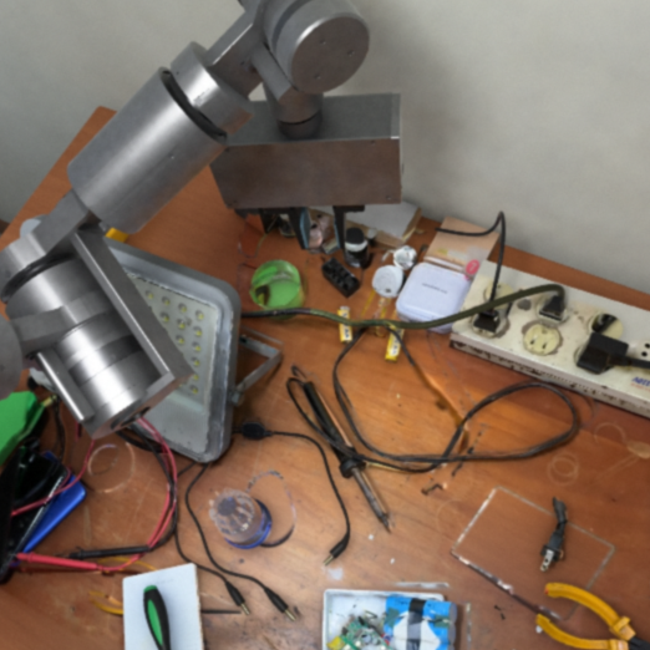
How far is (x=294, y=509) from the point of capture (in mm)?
783

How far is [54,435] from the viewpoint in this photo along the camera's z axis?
854 millimetres

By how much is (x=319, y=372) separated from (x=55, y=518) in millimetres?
344

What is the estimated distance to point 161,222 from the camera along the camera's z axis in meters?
0.977

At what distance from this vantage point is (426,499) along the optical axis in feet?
2.536

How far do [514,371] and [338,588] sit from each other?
1.002ft

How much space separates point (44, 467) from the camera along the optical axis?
81.6cm

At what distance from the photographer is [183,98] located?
43.7 centimetres

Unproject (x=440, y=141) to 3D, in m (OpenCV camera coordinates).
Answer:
(0.121, -0.195, 0.800)

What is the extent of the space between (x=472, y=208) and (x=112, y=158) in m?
0.525

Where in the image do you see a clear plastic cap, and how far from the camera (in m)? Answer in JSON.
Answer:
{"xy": [238, 517], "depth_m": 0.703}

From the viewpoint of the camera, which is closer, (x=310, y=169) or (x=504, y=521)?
(x=310, y=169)

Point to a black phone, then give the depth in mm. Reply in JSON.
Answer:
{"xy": [34, 491], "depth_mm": 804}

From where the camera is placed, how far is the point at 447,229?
886 mm

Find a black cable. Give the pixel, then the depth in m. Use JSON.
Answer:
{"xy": [471, 412], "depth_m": 0.805}

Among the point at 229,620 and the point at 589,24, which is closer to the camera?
the point at 589,24

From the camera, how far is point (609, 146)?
2.284 ft

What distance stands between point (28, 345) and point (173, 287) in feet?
0.893

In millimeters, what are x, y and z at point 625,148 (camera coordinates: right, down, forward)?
(269, -158, 690)

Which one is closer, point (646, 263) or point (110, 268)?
point (110, 268)

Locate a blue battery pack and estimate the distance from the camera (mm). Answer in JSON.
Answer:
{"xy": [406, 623], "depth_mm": 692}
